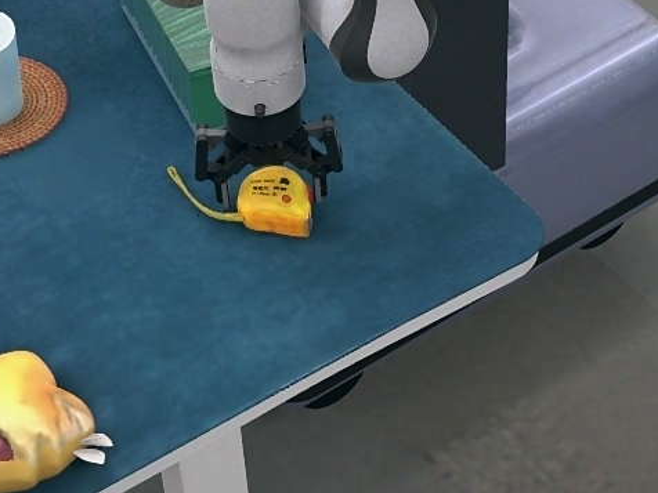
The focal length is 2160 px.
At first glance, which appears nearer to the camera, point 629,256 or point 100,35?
point 100,35

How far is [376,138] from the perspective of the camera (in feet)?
7.465

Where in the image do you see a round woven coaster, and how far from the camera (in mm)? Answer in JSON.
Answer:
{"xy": [13, 136], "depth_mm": 2294}

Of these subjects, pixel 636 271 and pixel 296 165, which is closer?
pixel 296 165

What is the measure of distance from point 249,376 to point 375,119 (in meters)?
0.372

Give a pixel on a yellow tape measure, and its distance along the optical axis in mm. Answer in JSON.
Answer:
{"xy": [282, 205], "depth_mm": 2160}

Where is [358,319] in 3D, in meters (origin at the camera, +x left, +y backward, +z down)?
(-0.029, -2.102, 0.071)

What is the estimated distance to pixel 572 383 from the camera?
2.964m

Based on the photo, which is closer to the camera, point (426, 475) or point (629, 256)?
point (426, 475)

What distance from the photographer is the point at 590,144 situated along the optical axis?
111.79 inches

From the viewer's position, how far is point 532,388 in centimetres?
296.1

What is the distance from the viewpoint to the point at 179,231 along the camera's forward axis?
7.202 feet

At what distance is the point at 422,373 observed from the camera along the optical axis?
298.8 cm

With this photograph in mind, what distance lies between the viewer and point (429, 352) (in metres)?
3.013

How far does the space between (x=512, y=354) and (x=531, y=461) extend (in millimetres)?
190

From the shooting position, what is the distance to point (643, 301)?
306.1 centimetres

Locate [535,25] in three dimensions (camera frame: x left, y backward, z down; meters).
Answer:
(-0.280, -2.924, -0.299)

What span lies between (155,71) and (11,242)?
28.5cm

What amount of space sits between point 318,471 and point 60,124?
0.763 metres
